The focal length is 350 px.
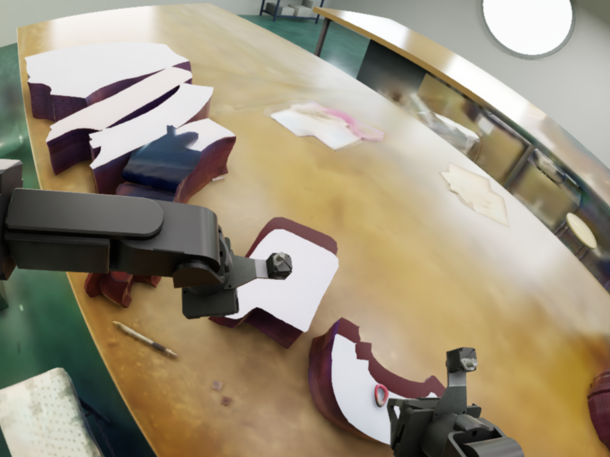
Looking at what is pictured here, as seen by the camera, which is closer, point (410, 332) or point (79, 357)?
point (410, 332)

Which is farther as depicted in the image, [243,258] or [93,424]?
[93,424]

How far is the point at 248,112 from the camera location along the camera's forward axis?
46.43 inches

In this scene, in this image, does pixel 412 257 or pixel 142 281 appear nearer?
pixel 142 281

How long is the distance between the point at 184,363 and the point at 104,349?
14.7 cm

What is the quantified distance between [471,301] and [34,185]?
2210 millimetres

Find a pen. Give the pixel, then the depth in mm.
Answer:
(164, 351), 541 mm

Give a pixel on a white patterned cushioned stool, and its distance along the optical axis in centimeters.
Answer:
[47,451], 49.3 centimeters

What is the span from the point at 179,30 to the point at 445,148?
1.575 meters

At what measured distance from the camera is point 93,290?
56.4cm

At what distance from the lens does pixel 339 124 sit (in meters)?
1.275

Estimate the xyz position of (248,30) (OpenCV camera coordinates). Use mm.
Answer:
(-346, -1253, 1949)

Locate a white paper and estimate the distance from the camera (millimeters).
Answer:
(467, 185), 1249 millimeters

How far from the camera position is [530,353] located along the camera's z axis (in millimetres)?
757

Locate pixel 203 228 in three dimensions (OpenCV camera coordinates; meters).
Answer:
(-0.099, -0.001, 0.335)

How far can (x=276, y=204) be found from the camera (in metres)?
0.881

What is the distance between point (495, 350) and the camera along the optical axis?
73.7 centimetres

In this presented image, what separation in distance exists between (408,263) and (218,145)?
568 millimetres

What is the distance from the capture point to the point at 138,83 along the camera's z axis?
95.8 cm

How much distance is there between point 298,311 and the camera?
56.0 cm
